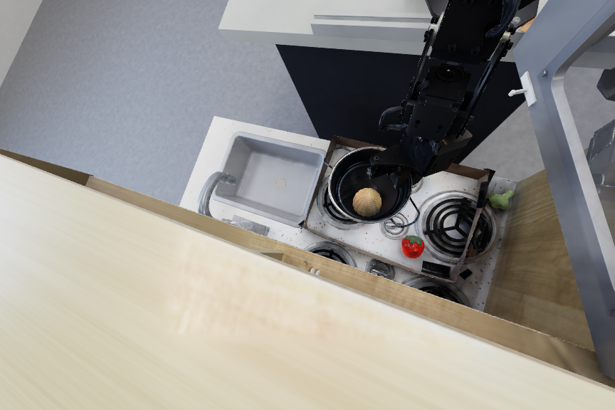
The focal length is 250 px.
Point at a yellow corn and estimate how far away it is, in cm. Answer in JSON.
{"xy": [363, 203], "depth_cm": 29.0}
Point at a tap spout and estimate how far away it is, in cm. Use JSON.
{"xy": [223, 176], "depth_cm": 45.2}
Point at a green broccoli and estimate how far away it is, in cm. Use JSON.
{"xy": [502, 203], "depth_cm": 43.2}
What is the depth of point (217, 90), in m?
1.463
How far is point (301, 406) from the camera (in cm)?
10.0
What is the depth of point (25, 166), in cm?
18.0
